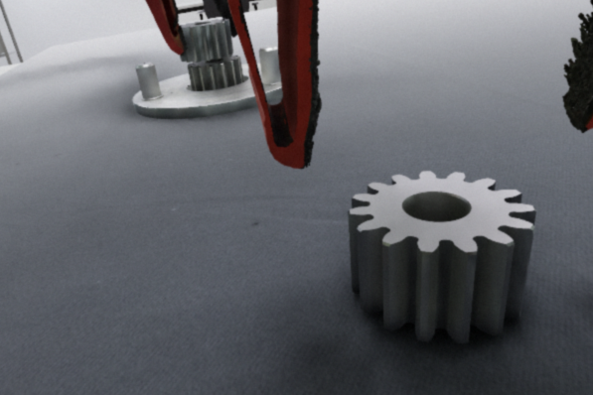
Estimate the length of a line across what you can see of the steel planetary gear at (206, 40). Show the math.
Actual size ≈ 3.4 cm
Edge pixels: (186, 43), (231, 37)
Size in the image = √((231 − 186)² + (43 − 37)²) = 45 px
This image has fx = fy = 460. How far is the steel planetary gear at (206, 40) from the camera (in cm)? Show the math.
Depth = focal length × actual size ÷ size in the image = 460 × 3.4 ÷ 45 = 34.8 cm
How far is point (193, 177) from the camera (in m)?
0.218
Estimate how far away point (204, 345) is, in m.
0.117
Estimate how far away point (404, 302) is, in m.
0.110
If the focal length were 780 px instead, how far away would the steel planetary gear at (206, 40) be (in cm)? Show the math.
Depth = focal length × actual size ÷ size in the image = 780 × 3.4 ÷ 45 = 58.9 cm
